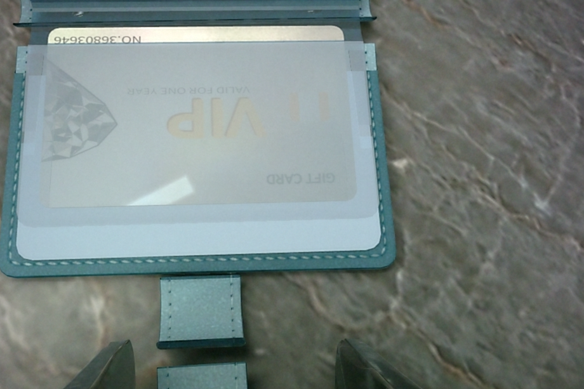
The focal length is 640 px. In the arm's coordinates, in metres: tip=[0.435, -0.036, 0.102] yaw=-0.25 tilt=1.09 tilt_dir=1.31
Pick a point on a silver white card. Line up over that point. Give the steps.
Silver white card: pixel (100, 33)
Spot straight below the gripper: (230, 342)
Gap right in the image ~ -0.035 m
Gap up in the image ~ 0.089 m
Image right, in the arm's axes = (cos(yaw), sin(yaw)) = (cos(-0.25), sin(-0.25)) = (0.969, -0.247)
Image up, in the arm's axes = (-sin(yaw), cos(yaw)) = (0.247, 0.969)
Move = gap right * image right + gap up * image up = -0.035 * (0.969, -0.247) + 0.089 * (0.247, 0.969) = (-0.012, 0.095) m
Goal = tip + move = (0.435, -0.036) + (-0.012, 0.095) = (0.423, 0.059) m
Distance to move = sqrt((-0.012)**2 + 0.095**2) = 0.096 m
Lined up to begin with (within 0.02 m)? 0.096 >= 0.02, so no
